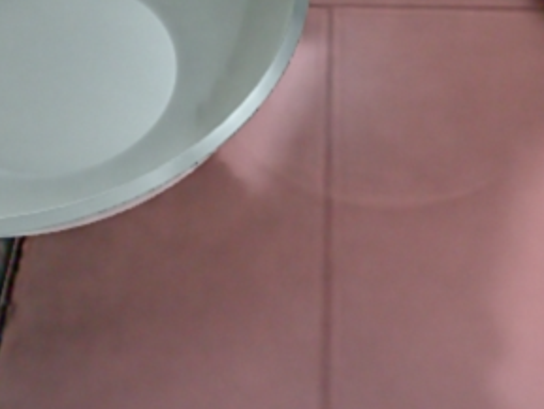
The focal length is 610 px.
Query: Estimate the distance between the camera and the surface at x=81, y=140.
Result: About 7.5 inches.
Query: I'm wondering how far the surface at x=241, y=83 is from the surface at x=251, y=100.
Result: About 1.7 inches.
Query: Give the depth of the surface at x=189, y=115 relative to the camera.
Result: About 7.5 inches.
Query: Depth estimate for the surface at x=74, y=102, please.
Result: About 7.7 inches.
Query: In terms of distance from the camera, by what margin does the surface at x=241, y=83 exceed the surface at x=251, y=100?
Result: About 1.6 inches.
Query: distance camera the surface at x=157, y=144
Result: About 7.4 inches.
